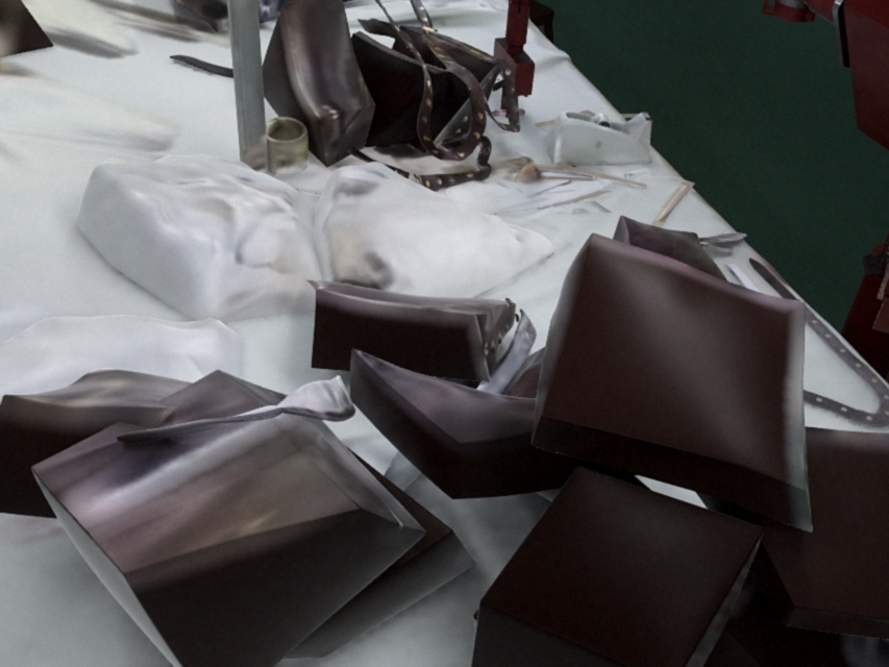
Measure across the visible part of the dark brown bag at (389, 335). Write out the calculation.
True size ≈ 32.9 cm
Opposite edges: (313, 328), (531, 349)
Size in the image = √((531 − 313)² + (349 − 328)²) = 219 px
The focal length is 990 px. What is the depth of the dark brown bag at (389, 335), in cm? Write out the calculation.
Distance from the camera = focal length × true size / size in the image = 990 × 32.9 / 219 = 148.7 cm
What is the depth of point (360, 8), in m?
2.61
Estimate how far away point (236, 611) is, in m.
0.96
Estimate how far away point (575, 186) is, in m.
2.04
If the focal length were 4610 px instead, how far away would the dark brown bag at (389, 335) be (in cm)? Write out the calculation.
Distance from the camera = focal length × true size / size in the image = 4610 × 32.9 / 219 = 692.6 cm
